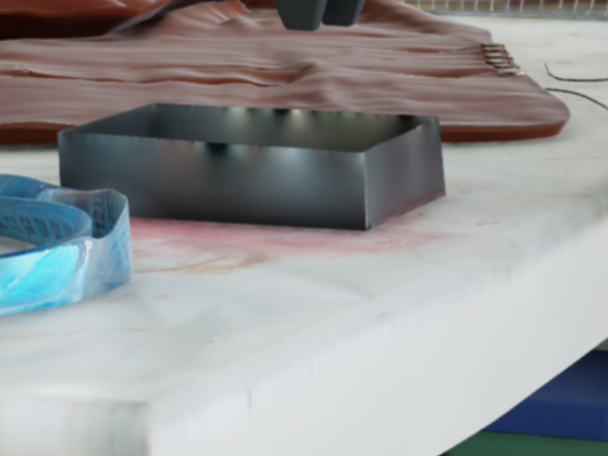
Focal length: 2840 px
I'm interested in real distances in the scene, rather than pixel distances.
Question: Point <134, 414> from point <562, 116>, distance? Roughly is fine.
Answer: approximately 53 centimetres

Question: Point <290, 386> from point <510, 204>, distance? Roughly is fine.
Answer: approximately 26 centimetres

Question: Point <398, 105> from point <381, 72>, distance? Roughly is fine.
Answer: approximately 13 centimetres

Question: In this picture, how far from the camera is point <562, 116>? Roughly is fine.
Answer: approximately 124 centimetres

Question: How far does the camera sit from point <510, 204>? Roughly is fine.
Answer: approximately 105 centimetres

Question: How much distance separates the camera from point <290, 386>? Roughly is fine.
Answer: approximately 81 centimetres

Question: camera to point <381, 72> longer than camera to point <130, 365>?
Answer: yes

Question: Figure out whether point <398, 105> or point <134, 414> is nearer the camera.
Answer: point <134, 414>

